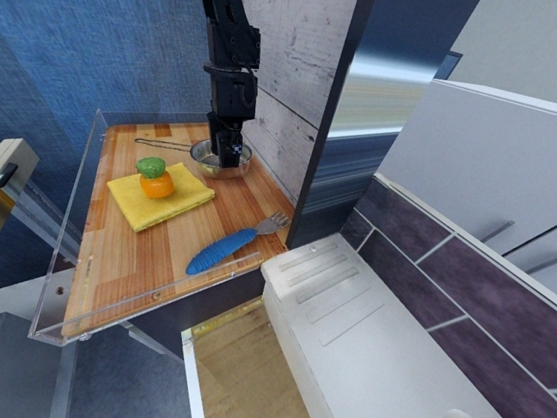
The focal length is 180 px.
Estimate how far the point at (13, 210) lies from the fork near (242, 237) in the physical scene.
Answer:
18.3 inches
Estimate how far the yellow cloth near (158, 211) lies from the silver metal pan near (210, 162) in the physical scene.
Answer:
5.4 inches
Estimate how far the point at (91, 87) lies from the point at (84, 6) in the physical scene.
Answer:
5.0 inches
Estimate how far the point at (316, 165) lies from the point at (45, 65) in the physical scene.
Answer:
21.1 inches
